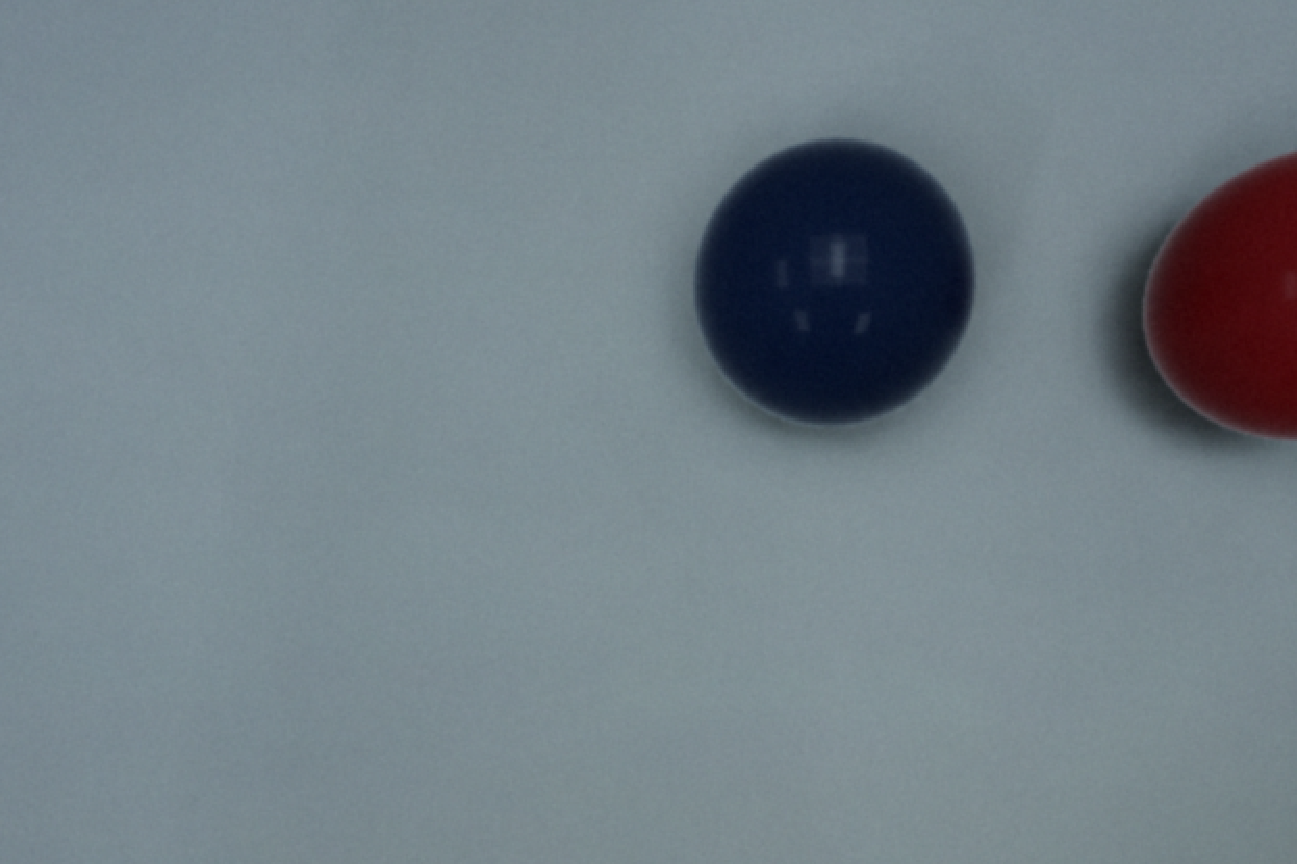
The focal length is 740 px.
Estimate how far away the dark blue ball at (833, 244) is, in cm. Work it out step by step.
True span: about 3.1 cm
Edges: (833, 137), (833, 426)
Span in pixels = 426 - 137 = 289 px
Depth = focal length * true span / span in pixels = 740 * 3.1 / 289 = 7.9 cm
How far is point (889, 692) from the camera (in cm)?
10.6
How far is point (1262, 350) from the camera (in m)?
0.079
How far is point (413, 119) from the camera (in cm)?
11.2
